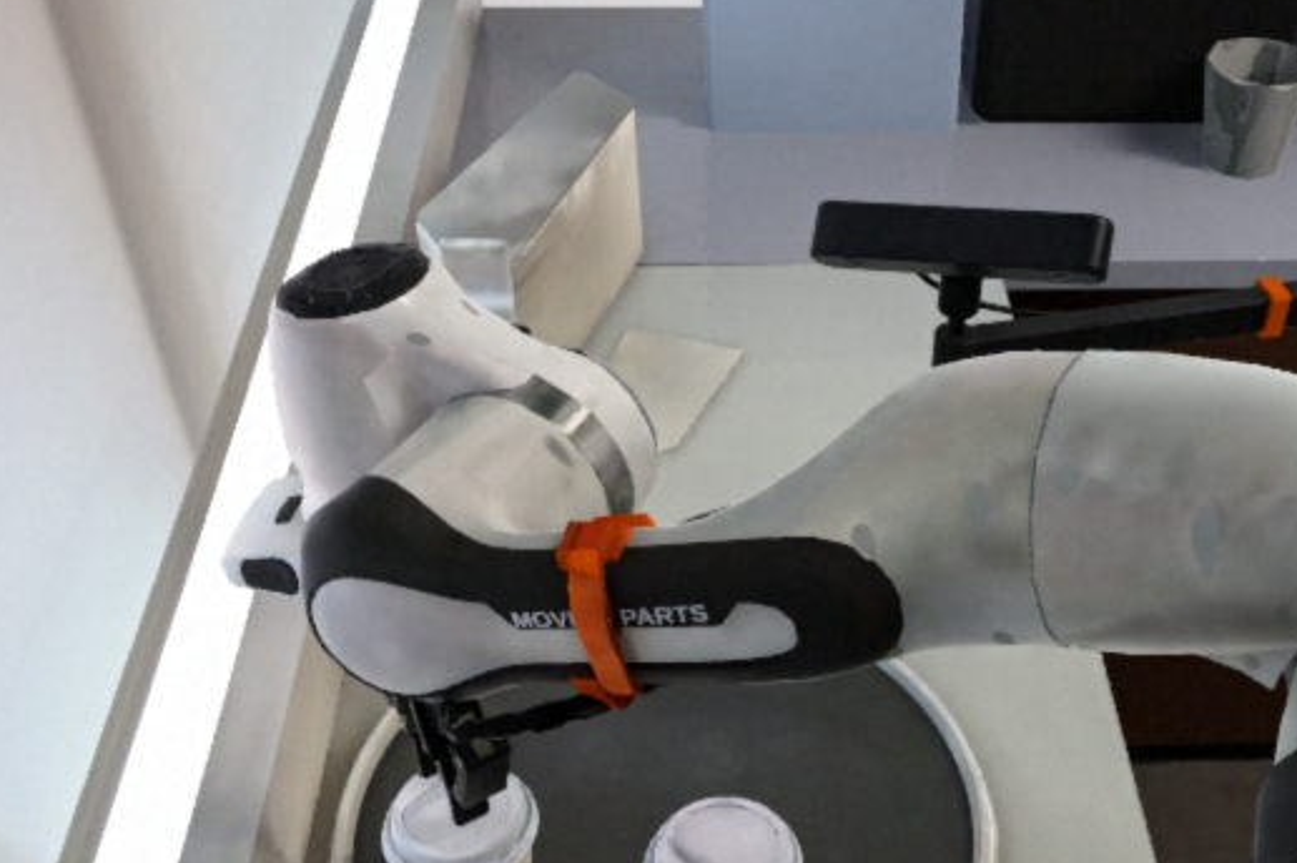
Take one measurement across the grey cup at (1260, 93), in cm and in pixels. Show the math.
Physical size ~ 15.7 cm
Edge pixels: (1258, 177), (1262, 38)
Size in the image = sqrt((1262 - 1258)**2 + (177 - 38)**2) = 139 px
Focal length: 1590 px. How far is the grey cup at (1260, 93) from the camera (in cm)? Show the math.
Distance = focal length * physical size / size in the image = 1590 * 15.7 / 139 = 179.6 cm
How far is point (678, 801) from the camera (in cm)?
111.1
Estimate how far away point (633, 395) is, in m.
0.712
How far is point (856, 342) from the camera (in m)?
1.551
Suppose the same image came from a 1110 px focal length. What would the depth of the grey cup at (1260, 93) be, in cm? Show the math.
Distance = focal length * physical size / size in the image = 1110 * 15.7 / 139 = 125.4 cm
